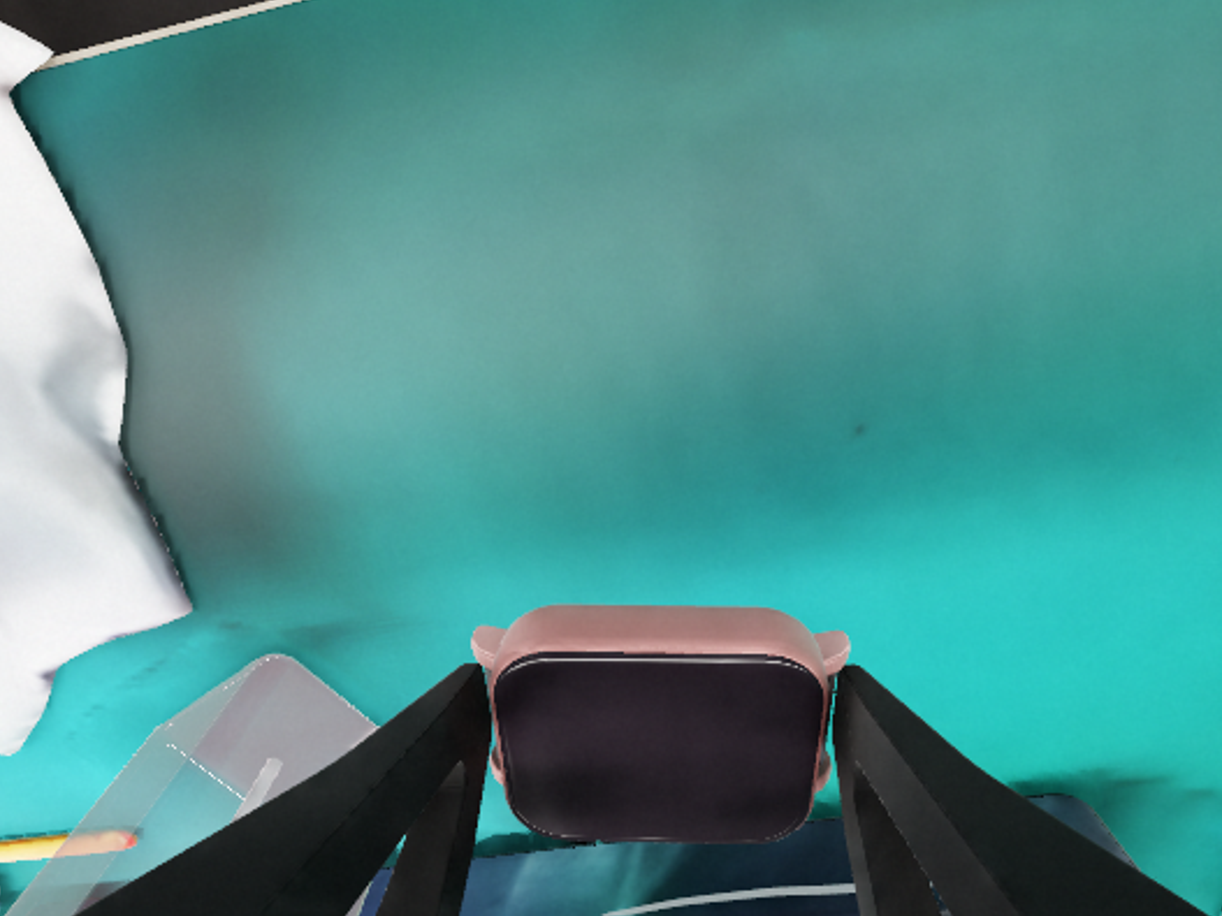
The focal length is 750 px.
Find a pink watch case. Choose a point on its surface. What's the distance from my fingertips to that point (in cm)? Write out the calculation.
Where the fingertips would meet: at (659, 700), depth: about 11.8 cm
Pink watch case: at (585, 738), depth: about 10.5 cm
Forward = object depth - fingertip depth = 10.5 - 11.8 = -1.3 cm
Right of the fingertips: about -1.0 cm
Down from the fingertips: about 0.3 cm
Straight-line distance = sqrt(forward^2 + right^2 + down^2) = sqrt((-1.3)^2 + (-1.0)^2 + 0.3^2) = 1.7 cm
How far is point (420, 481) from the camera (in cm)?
17.6
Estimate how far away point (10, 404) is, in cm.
16.4
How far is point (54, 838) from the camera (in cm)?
24.2
